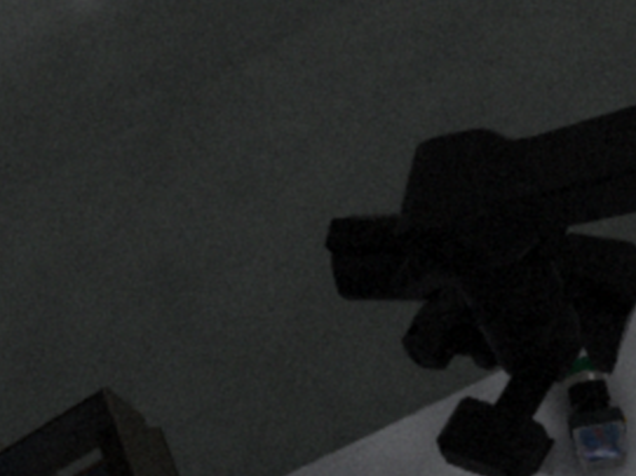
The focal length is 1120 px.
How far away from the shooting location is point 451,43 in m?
2.063

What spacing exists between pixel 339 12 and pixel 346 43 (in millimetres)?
71

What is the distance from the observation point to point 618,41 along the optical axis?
6.505 ft

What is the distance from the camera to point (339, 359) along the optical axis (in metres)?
1.852

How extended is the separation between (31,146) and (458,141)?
170.7 centimetres

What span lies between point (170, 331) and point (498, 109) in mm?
672

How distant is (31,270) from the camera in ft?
6.825

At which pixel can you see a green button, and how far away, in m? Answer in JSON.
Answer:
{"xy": [585, 392], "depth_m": 0.889}

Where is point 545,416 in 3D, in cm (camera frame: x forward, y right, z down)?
(92.0, 18.0, 14.3)

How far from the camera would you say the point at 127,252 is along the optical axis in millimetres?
2045

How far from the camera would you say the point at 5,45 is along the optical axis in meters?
2.341

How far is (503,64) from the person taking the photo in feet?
6.621

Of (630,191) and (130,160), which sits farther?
(130,160)

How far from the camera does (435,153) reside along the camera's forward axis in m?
0.640

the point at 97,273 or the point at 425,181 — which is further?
the point at 97,273

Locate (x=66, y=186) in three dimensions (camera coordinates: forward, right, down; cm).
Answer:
(214.4, -48.3, -10.1)

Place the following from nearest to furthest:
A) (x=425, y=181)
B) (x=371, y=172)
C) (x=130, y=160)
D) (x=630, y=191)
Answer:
(x=630, y=191) → (x=425, y=181) → (x=371, y=172) → (x=130, y=160)

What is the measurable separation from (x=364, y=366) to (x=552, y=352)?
3.671 ft
